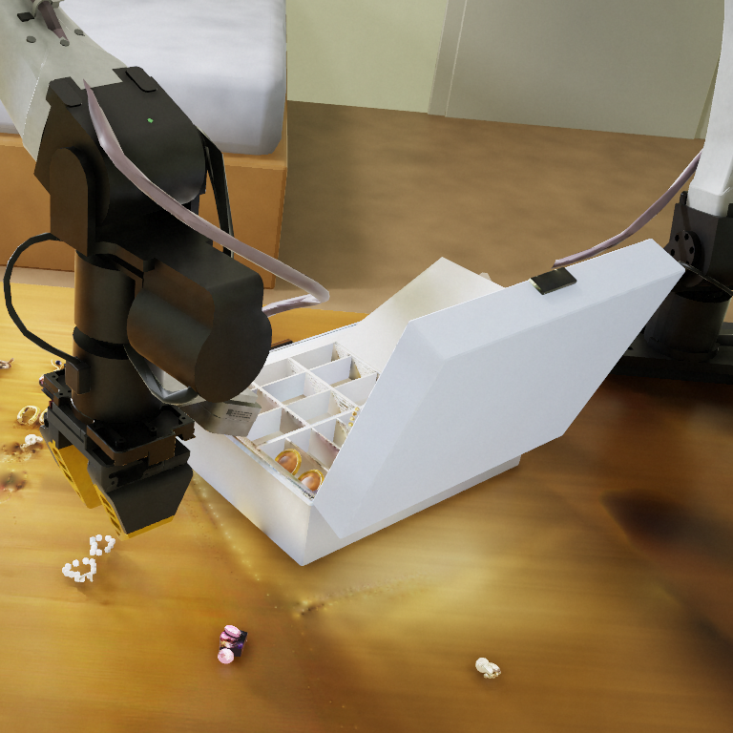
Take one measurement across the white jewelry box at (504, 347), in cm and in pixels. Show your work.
Real size ~ 34.6 cm
Edge pixels: (220, 493), (676, 260)
Size in the image = sqrt((676 - 220)**2 + (493 - 260)**2) = 512 px
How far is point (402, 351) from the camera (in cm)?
62.2
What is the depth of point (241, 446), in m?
0.784
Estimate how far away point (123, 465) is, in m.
0.670
